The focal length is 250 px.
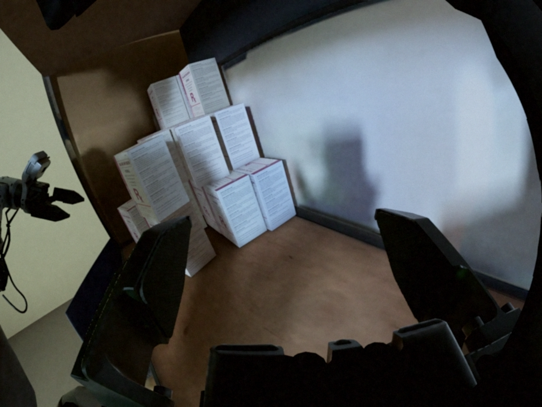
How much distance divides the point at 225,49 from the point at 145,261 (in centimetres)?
47.0

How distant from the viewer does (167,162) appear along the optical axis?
0.341 meters

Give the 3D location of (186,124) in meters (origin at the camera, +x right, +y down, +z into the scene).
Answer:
(-0.139, -0.128, 0.378)

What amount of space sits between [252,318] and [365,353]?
0.948ft

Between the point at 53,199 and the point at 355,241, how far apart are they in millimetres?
572

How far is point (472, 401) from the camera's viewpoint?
0.008 meters

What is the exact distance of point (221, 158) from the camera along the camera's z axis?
0.421 m

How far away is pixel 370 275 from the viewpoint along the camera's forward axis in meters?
0.292

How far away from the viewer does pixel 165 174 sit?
34.0 centimetres

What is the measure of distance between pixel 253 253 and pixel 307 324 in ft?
0.565

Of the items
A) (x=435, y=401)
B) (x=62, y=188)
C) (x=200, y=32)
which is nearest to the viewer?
(x=435, y=401)

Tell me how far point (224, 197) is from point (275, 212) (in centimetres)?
10.1

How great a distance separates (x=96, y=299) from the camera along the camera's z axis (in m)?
0.680

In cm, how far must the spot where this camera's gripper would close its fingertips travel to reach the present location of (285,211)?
35.1

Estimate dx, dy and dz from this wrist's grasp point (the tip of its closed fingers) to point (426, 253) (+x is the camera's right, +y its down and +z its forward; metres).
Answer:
(0.043, 0.009, -0.041)

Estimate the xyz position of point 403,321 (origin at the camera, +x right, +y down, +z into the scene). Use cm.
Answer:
(14.0, 12.5, 21.8)

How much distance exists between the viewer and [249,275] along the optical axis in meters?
0.359

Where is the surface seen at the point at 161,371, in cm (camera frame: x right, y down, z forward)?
(-13.1, 20.2, 23.3)

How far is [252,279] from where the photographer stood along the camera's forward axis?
350 millimetres

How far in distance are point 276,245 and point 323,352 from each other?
0.693 feet

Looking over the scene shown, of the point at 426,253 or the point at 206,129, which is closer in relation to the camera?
the point at 426,253

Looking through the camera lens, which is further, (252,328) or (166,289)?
(252,328)

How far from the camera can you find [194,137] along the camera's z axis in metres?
0.390

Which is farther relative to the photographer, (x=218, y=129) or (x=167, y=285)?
(x=218, y=129)

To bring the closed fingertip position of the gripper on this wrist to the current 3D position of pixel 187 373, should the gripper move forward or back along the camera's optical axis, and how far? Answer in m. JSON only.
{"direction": "forward", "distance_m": 0.118}

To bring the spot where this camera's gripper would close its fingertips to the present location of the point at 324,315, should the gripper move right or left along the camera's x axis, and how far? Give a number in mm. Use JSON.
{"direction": "right", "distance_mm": 54}

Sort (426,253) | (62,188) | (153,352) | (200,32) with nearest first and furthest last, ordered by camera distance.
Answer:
1. (426,253)
2. (153,352)
3. (62,188)
4. (200,32)
